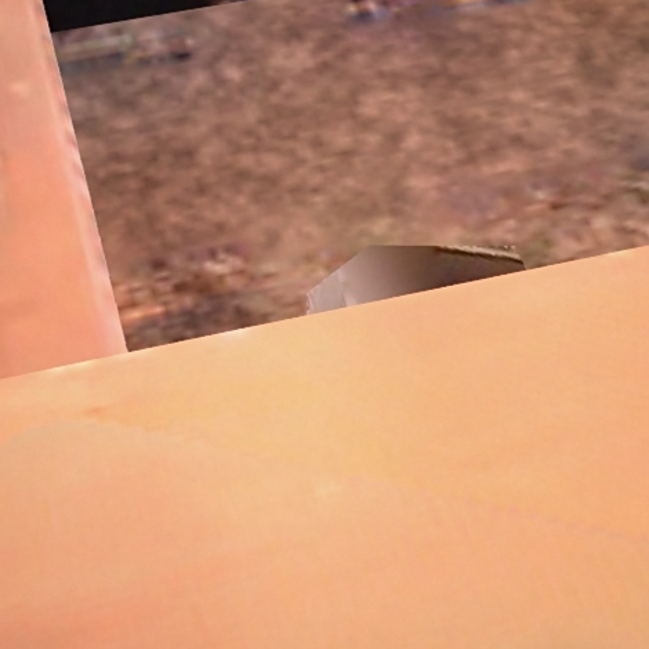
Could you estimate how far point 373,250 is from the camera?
110.6 centimeters
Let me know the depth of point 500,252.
111.4 centimeters
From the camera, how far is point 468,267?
110.2 centimeters
